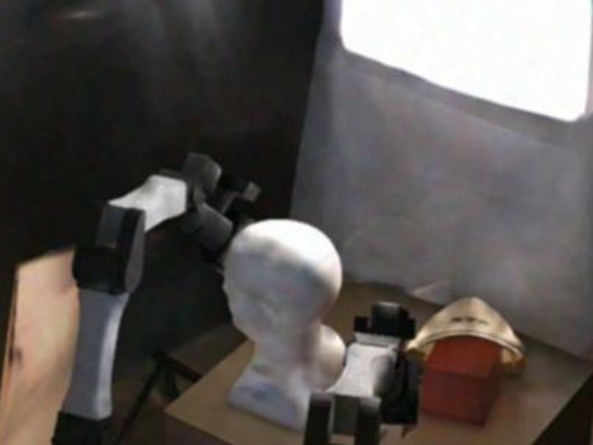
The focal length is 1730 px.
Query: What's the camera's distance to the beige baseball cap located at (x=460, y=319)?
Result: The camera is 9.4 ft from the beige baseball cap located at (x=460, y=319).
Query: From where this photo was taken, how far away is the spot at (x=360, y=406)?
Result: 7.2 ft.
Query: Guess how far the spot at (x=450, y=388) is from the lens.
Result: Roughly 9.2 ft.
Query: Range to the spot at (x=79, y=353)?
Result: It's about 8.6 ft away.
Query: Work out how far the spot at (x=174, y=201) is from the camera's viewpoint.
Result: Maybe 9.0 ft.
